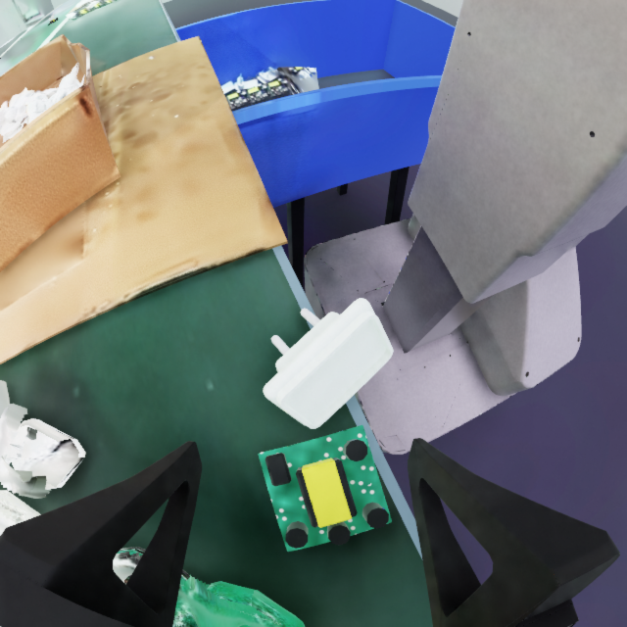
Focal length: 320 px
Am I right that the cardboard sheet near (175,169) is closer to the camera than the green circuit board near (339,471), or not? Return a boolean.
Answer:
false
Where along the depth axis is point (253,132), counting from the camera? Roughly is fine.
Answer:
Point (253,132) sits about 0.34 metres away.
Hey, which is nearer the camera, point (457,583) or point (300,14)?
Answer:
That would be point (457,583).
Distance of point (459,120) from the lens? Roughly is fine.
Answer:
0.24 metres, roughly.
